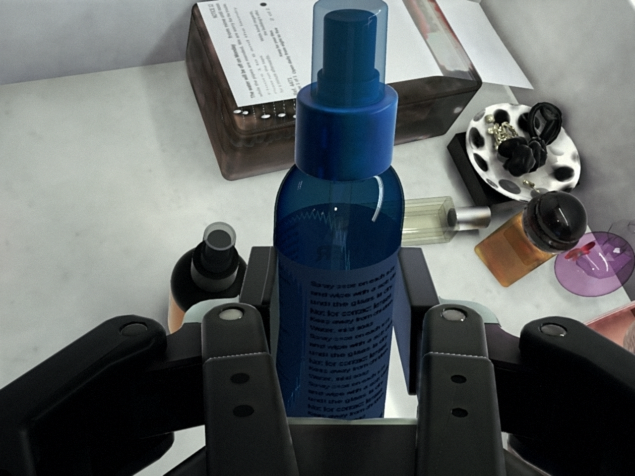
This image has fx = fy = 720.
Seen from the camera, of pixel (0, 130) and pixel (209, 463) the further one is pixel (0, 130).
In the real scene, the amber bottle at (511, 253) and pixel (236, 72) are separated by 0.24m, point to point.
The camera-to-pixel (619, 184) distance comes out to 0.56m.
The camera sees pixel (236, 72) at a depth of 0.52m.
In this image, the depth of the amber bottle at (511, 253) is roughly 0.54m.
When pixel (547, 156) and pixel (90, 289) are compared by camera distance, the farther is pixel (547, 156).
